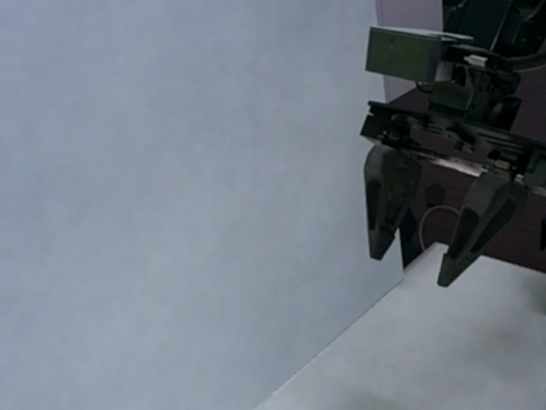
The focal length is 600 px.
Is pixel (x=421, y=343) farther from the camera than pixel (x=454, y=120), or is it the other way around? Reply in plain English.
In terms of distance to the camera, between pixel (x=421, y=343) and pixel (x=454, y=120) the larger belongs to pixel (x=421, y=343).
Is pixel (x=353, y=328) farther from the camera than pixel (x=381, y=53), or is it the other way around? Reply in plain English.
In terms of distance to the camera, between pixel (x=353, y=328) and pixel (x=381, y=53) the larger belongs to pixel (x=353, y=328).
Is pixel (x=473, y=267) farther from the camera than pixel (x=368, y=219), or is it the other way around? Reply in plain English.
In terms of distance to the camera, between pixel (x=473, y=267) and pixel (x=368, y=219) the larger belongs to pixel (x=473, y=267).
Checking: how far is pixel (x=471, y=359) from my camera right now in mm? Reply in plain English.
The distance between the lens and pixel (x=471, y=359) is 676 millimeters.
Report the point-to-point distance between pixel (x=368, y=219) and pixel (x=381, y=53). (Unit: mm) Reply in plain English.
The distance of pixel (x=368, y=219) from pixel (x=381, y=53) is about 133 millimeters.
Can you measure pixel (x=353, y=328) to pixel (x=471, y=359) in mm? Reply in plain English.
The segment joining pixel (x=353, y=328) and pixel (x=471, y=359) has a length of 159 millimeters.
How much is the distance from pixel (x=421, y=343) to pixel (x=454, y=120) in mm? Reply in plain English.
Going straight from pixel (x=421, y=343) to pixel (x=454, y=120) covers 403 millimeters.
